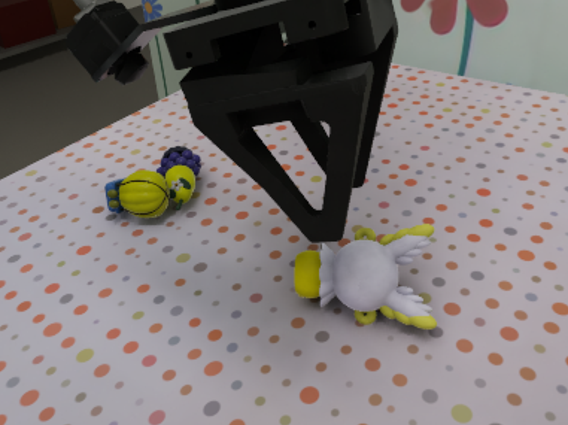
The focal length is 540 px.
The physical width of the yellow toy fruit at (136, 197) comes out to 4.3 centimetres.
